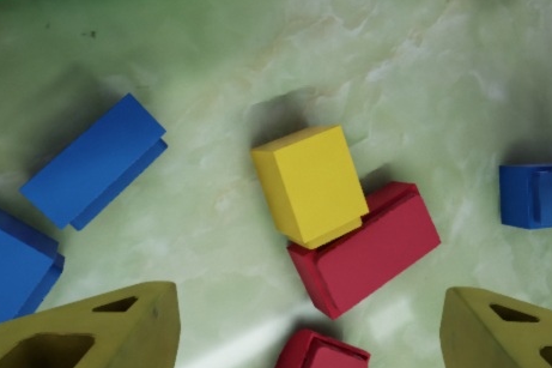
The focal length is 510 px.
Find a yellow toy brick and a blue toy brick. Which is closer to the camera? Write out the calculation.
Yellow toy brick: at (296, 200), depth ≈ 20.0 cm
Blue toy brick: at (84, 198), depth ≈ 17.2 cm
Compare the depths: 17.2 < 20.0
Closer: blue toy brick
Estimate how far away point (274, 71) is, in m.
0.234
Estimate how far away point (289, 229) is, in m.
0.212
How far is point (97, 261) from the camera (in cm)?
20.2
